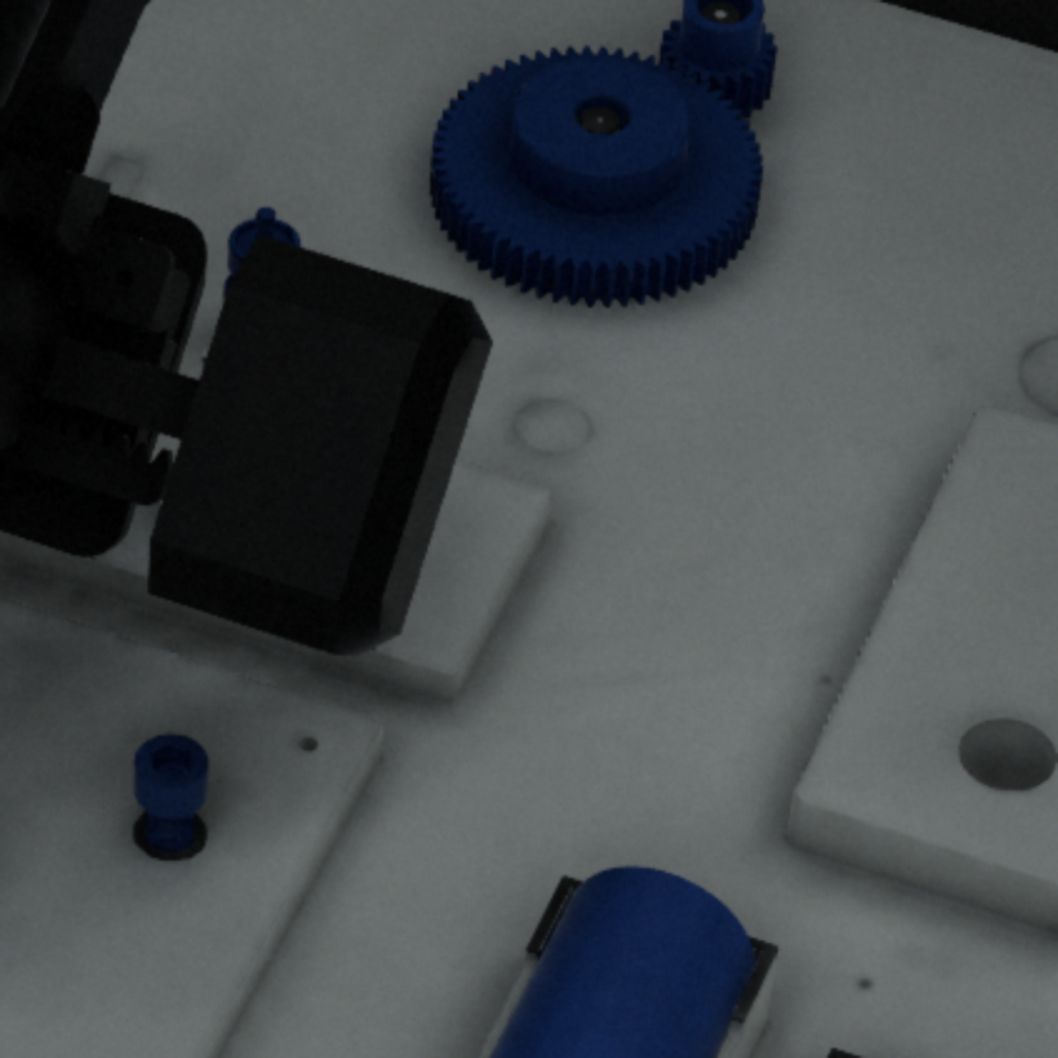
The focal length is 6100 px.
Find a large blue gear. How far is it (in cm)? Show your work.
Position in the image: (491, 163)
Endpoints: (430, 165), (760, 188)
Span in pixels = sqrt((760 - 430)**2 + (188 - 165)**2) = 331 px
True span ~ 6.2 cm
Depth = focal length * true span / span in pixels = 6100 * 6.2 / 331 = 114.3 cm
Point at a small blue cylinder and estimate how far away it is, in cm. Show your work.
Position in the image: (171, 759)
Endpoints: (132, 789), (207, 796)
Span in pixels = sqrt((207 - 132)**2 + (796 - 789)**2) = 75 px
True span ~ 1.3 cm
Depth = focal length * true span / span in pixels = 6100 * 1.3 / 75 = 105.7 cm
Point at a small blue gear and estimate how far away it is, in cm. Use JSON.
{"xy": [744, 58], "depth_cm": 117.2}
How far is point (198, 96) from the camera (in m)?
1.18
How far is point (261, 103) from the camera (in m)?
1.18
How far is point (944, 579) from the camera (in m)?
1.08
